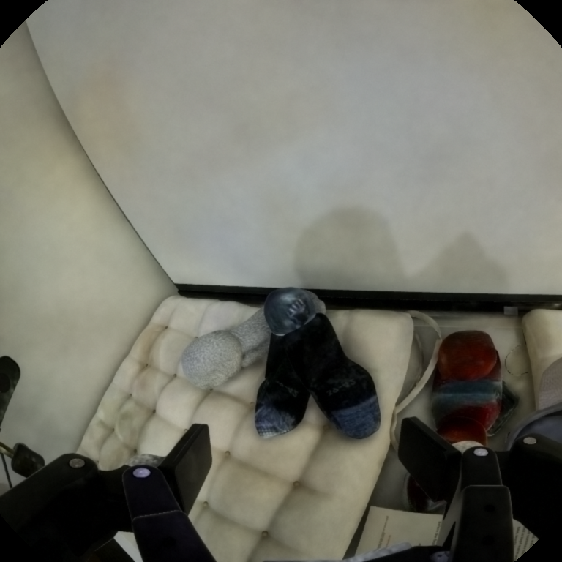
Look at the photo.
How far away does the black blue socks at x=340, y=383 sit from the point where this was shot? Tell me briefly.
I'd say 8.1 inches.

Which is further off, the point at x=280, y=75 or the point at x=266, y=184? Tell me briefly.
The point at x=266, y=184, it's more distant.

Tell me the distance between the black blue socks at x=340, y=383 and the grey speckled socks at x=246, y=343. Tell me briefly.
Estimated: 4.4 inches.

